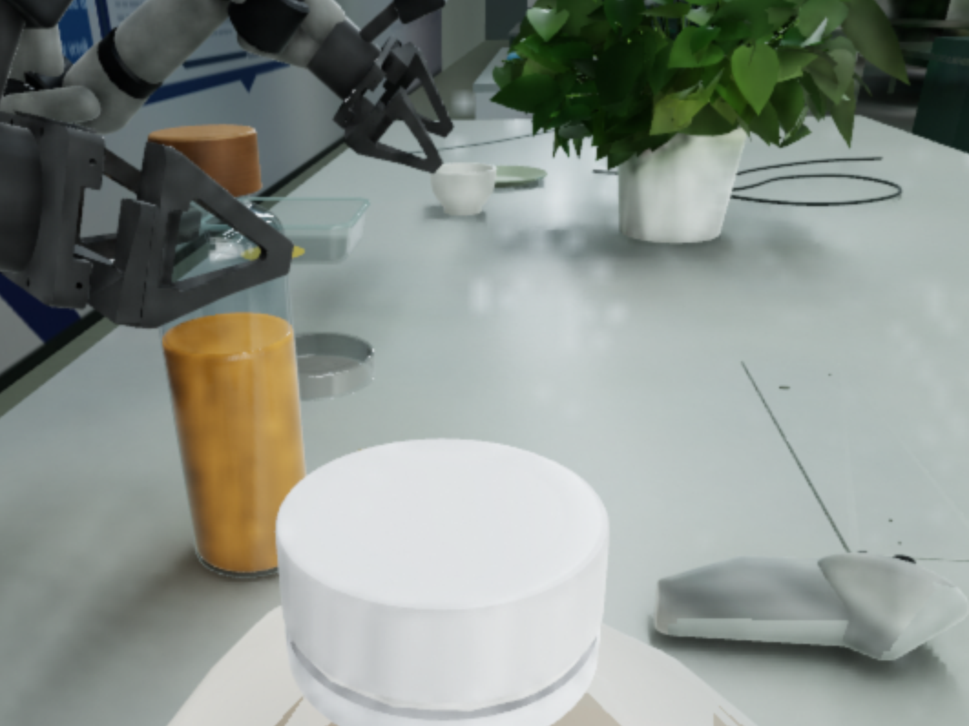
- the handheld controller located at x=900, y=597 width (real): 4.0 cm.
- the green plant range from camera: 92.6 cm.
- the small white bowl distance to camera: 123.8 cm.
